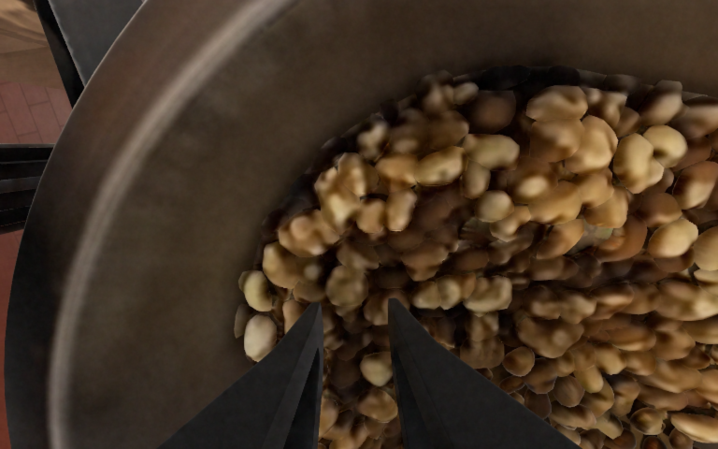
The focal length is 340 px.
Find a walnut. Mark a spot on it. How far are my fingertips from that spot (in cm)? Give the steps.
Where the fingertips would meet: pixel (354, 314), depth ~ 11.6 cm
Walnut: pixel (343, 287), depth ~ 12.3 cm
Ahead = object depth - fingertip depth = 12.3 - 11.6 = 0.7 cm
Right of the fingertips ~ -0.4 cm
Down from the fingertips ~ -0.8 cm
Total distance = sqrt(ahead**2 + right**2 + down**2) = sqrt(0.7**2 + (-0.4)**2 + (-0.8)**2) = 1.1 cm
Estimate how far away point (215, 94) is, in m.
0.064
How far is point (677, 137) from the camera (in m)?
0.105
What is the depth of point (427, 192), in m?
0.115
